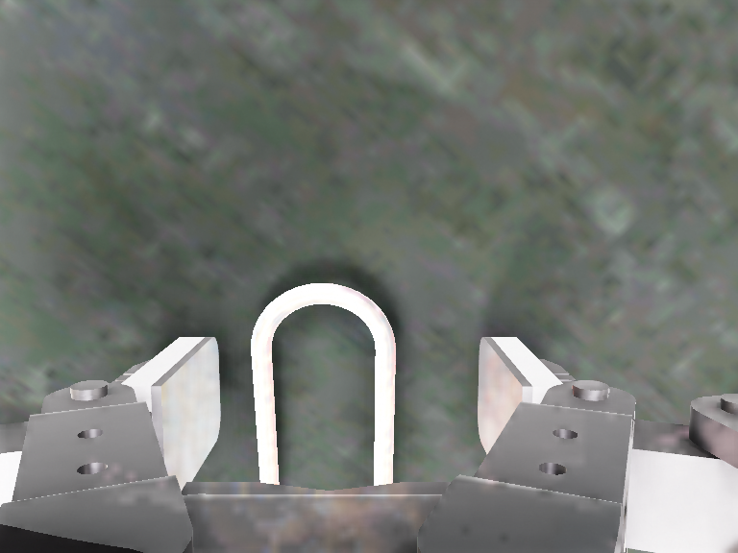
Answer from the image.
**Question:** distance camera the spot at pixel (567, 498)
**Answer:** Approximately 0.049m.

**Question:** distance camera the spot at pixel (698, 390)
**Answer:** Approximately 0.153m.

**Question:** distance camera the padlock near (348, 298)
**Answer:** Approximately 0.134m.

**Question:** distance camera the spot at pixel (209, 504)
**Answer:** Approximately 0.066m.

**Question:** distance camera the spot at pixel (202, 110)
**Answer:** Approximately 0.128m.

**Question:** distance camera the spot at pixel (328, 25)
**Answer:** Approximately 0.123m.

